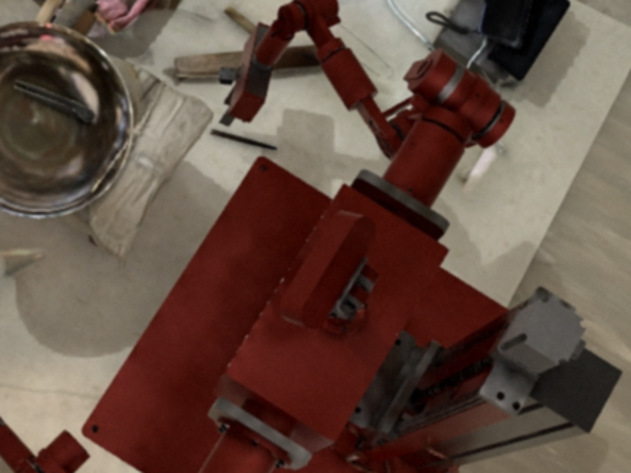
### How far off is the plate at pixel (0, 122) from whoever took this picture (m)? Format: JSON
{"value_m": 2.30}

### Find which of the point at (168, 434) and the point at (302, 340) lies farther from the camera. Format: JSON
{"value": "point at (168, 434)"}

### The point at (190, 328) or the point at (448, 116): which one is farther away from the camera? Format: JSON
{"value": "point at (190, 328)"}

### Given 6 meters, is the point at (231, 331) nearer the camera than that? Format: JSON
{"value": true}

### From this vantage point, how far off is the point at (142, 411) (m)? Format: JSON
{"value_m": 2.28}

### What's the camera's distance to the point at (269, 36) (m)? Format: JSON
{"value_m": 2.37}

